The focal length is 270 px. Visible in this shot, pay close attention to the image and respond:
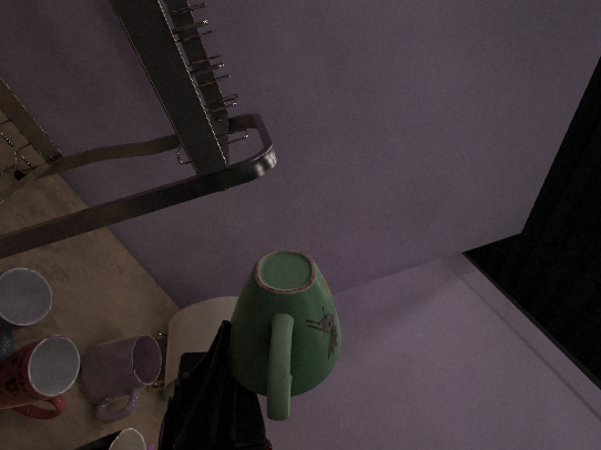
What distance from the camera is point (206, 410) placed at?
0.542ft

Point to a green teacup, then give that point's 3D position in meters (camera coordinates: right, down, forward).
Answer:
[286,288], at (-0.010, 0.039, 0.160)

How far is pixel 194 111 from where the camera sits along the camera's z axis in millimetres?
219

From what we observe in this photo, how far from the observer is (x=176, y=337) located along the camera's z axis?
0.628m

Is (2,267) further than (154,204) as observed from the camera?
Yes

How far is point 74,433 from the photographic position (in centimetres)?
38.8

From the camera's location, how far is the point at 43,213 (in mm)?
462

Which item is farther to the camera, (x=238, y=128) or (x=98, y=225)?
(x=238, y=128)

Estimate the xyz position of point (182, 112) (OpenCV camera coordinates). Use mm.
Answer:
(-98, -91, 217)

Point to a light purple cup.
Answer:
(108, 378)

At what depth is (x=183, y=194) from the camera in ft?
0.850

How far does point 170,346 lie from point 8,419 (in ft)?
1.063

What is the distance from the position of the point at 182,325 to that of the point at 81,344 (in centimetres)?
21.7

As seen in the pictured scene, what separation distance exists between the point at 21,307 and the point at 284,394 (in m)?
0.400

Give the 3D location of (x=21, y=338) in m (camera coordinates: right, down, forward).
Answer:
(-0.399, 0.162, 0.360)

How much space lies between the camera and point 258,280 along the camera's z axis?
16.2 centimetres

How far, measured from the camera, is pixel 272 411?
13.0 cm

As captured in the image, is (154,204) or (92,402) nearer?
(154,204)

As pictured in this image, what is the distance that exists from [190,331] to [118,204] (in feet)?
1.557
